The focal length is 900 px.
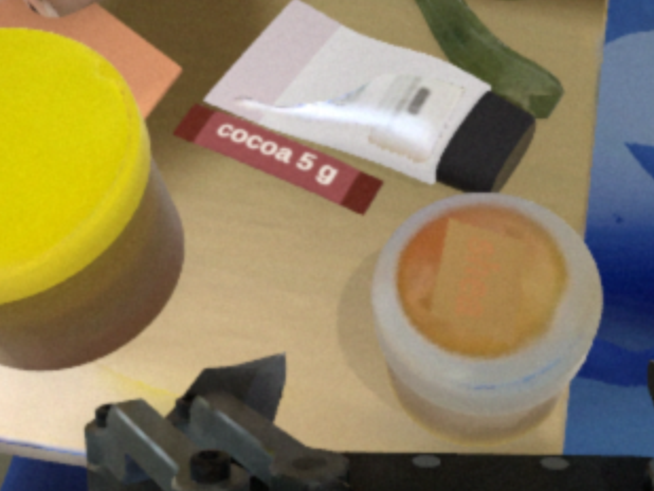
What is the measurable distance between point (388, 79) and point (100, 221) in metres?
0.136

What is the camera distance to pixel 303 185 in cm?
35.1

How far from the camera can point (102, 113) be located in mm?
287

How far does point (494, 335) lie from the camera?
254mm

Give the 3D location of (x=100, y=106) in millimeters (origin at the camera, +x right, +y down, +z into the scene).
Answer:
(-69, -42, 288)

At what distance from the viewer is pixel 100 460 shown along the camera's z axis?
15.7cm

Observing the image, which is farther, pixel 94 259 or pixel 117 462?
pixel 94 259

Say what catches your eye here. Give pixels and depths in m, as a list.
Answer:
- white tube (339, 68): 0.376 m
- long green strand (479, 45): 0.373 m
- flat red packet (295, 168): 0.353 m

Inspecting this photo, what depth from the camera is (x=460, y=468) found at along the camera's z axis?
0.445 ft

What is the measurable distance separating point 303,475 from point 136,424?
33mm

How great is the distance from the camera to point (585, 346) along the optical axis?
250 mm

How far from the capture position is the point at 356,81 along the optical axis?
36.5 cm

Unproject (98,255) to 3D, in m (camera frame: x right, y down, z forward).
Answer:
(-0.067, 0.003, 0.278)

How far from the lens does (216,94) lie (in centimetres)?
37.9

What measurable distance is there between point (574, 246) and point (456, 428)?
0.069m

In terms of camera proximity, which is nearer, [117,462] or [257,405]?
[117,462]

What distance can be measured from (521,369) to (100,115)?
149mm

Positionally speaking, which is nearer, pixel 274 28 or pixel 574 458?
pixel 574 458
